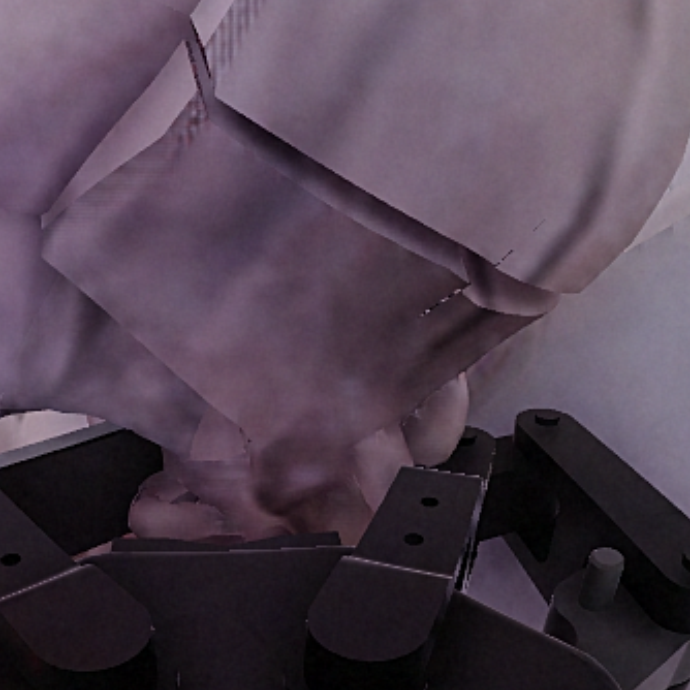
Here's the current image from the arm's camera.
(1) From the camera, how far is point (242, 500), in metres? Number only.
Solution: 0.114
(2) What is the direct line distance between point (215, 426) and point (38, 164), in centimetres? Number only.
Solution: 5.5
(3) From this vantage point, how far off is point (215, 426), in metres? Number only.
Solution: 0.109
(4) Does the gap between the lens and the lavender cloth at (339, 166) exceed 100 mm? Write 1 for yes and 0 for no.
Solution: 0
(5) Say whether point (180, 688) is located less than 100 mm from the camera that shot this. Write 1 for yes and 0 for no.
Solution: 1
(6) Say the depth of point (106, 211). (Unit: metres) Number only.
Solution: 0.066
